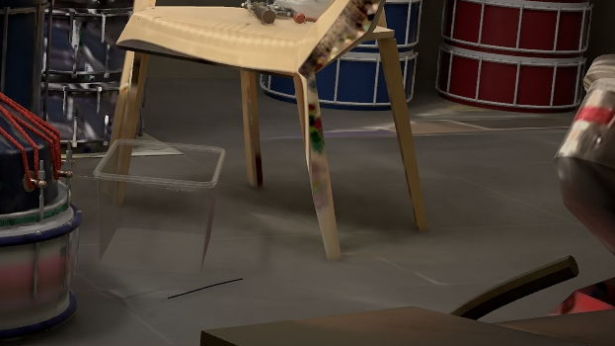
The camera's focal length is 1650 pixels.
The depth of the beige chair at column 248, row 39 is 3.13 metres.
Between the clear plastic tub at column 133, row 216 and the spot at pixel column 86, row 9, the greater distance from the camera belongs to the spot at pixel column 86, row 9.
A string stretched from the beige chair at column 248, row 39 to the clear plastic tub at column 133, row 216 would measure 0.47 metres.
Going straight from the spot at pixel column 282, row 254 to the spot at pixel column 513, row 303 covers 0.46 metres.
